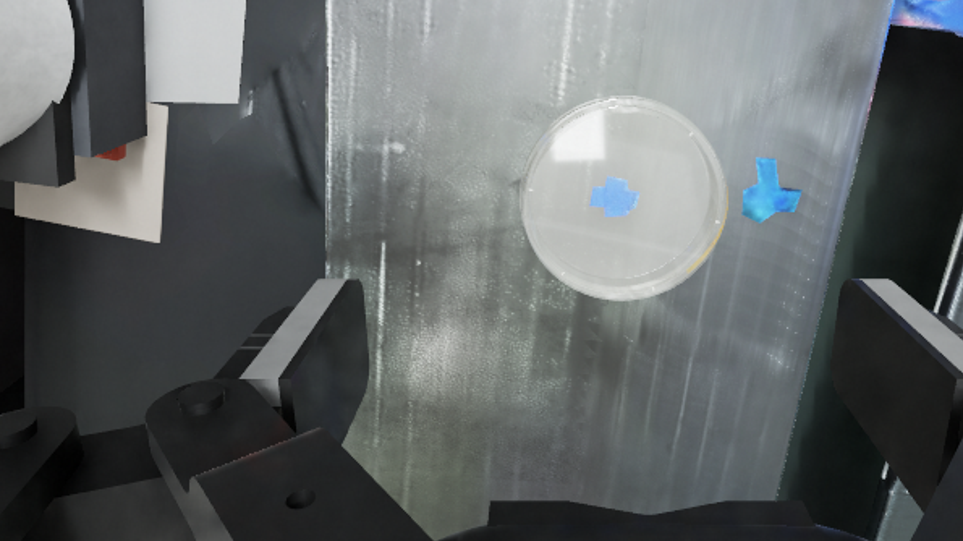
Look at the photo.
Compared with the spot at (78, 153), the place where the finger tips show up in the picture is lower.
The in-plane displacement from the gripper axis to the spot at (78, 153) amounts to 0.285m left and 0.033m down.
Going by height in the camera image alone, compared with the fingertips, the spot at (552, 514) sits lower.
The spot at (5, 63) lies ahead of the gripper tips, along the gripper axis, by 0.240m.
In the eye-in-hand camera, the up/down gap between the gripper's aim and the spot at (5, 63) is 0.024m up.
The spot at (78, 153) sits 0.409m from the gripper's fingertips.
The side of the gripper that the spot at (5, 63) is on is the left.
